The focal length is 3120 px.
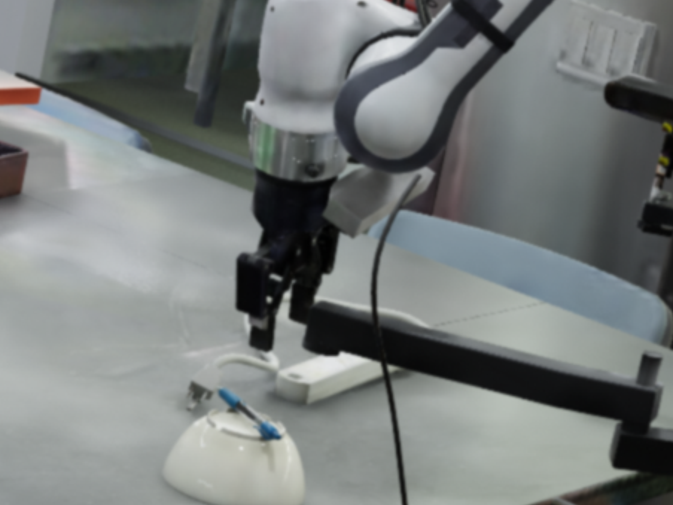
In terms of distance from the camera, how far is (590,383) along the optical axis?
79.71 inches

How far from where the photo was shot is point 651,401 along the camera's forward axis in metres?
2.015

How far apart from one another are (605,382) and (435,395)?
1209 millimetres

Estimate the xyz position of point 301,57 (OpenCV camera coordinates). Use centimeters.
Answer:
(-3.0, -16.9, 270.0)

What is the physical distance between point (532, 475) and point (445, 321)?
49.8cm

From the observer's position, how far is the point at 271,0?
2.711 metres

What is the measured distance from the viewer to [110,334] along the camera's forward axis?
3197 mm

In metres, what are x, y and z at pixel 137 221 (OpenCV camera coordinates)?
(-0.233, -0.037, 3.649)

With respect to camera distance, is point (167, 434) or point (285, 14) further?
point (167, 434)

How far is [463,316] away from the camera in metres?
3.544

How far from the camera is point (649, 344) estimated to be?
3.593 m

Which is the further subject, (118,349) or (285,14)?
(118,349)

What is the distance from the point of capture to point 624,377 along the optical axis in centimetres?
203.4

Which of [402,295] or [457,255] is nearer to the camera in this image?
[402,295]

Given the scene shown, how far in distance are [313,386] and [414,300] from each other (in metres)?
0.487

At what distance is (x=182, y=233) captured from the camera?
11.938 ft

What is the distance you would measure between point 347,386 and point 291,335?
0.178 metres
